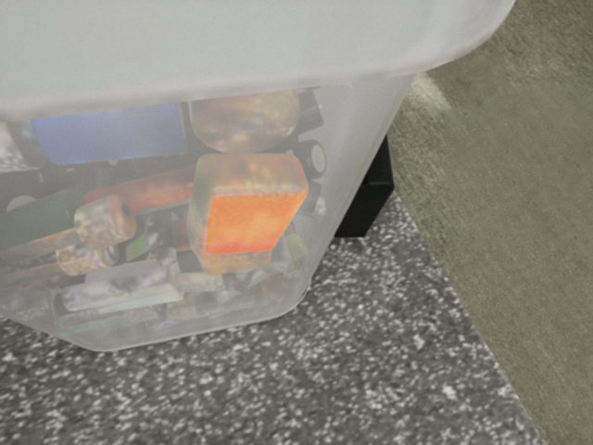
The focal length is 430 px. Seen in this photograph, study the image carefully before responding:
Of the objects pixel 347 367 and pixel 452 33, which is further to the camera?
pixel 347 367

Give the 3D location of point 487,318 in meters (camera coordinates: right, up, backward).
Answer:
(0.524, -0.263, -1.168)

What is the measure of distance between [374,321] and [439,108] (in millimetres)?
1447

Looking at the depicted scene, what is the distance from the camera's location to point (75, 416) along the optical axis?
0.22 m

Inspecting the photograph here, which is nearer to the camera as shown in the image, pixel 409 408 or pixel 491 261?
pixel 409 408

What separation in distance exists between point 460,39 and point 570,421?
1.29 metres

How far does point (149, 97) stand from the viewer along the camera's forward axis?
0.06m

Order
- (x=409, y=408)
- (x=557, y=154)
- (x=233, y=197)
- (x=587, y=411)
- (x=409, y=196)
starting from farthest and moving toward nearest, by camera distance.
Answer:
(x=557, y=154), (x=409, y=196), (x=587, y=411), (x=409, y=408), (x=233, y=197)

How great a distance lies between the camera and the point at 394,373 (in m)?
0.24

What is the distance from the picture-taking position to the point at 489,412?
234 millimetres

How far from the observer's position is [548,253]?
128.3 centimetres

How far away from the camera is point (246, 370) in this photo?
235 millimetres

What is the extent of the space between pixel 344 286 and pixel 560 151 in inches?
60.52

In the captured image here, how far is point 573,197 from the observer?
139.3 cm

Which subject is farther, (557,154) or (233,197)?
(557,154)

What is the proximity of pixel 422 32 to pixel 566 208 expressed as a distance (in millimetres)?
1558

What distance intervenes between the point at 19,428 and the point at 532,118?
1737 mm

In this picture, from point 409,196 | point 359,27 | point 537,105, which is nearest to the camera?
point 359,27

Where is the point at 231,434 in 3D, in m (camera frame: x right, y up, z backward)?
(-0.034, -0.109, -0.219)

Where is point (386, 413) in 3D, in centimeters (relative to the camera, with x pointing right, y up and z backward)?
(4.9, -10.3, -23.0)

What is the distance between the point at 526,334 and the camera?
3.790ft

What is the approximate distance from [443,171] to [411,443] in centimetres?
128.3

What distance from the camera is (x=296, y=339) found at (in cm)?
24.5
